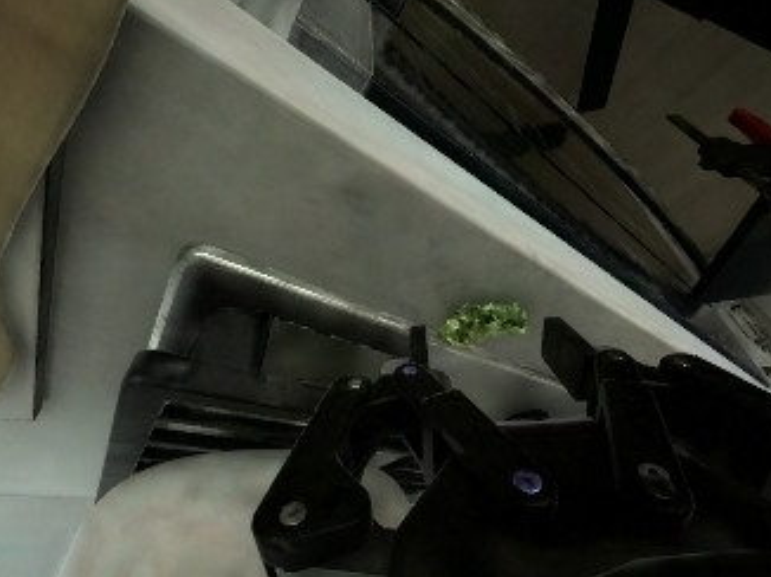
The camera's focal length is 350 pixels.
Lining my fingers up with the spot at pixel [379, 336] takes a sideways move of five centimetres to the left.
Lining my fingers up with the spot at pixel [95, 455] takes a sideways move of thirty-three centimetres to the left.
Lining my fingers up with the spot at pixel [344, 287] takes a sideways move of seven centimetres to the left.
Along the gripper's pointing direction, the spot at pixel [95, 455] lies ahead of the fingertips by eleven centimetres.
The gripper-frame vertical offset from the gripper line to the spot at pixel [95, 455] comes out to eighteen centimetres down.
